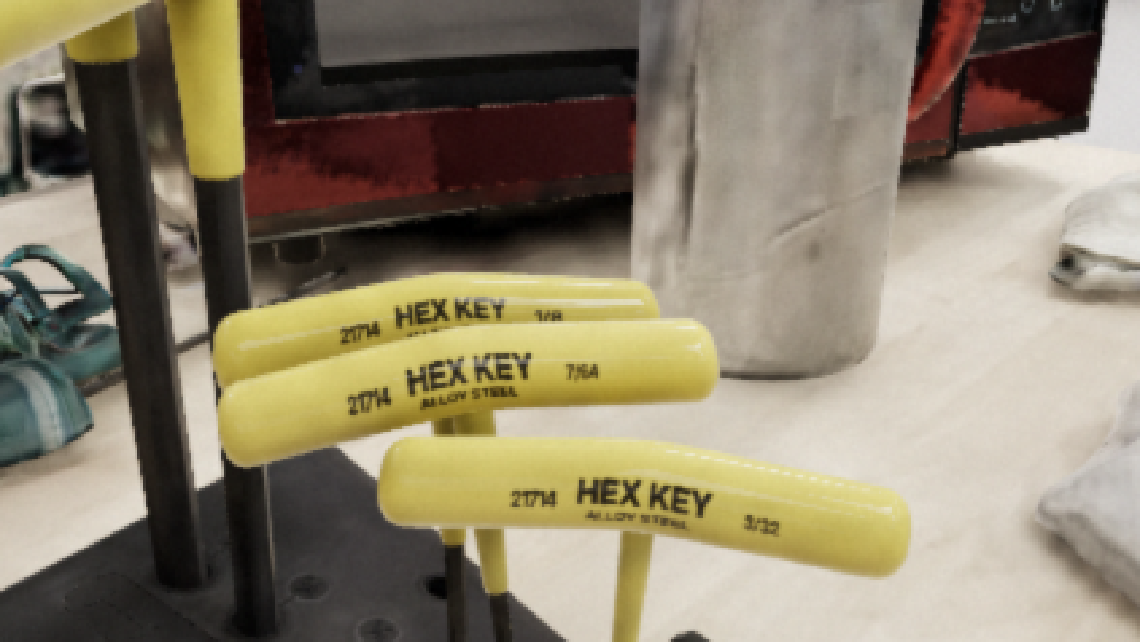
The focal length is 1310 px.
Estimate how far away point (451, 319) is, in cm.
22.4
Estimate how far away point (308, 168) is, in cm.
52.3
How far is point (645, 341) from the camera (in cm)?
20.6
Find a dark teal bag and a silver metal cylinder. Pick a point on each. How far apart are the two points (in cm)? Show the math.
Dark teal bag: pixel (17, 411), depth ≈ 42.9 cm
Silver metal cylinder: pixel (769, 165), depth ≈ 45.3 cm
Offset in the image plane ≈ 26.5 cm
Depth offset = 45.3 - 42.9 = 2.4 cm
Straight-line distance = √(offset in the image plane² + depth offset²) = √(26.5² + 2.4²) = 26.6 cm
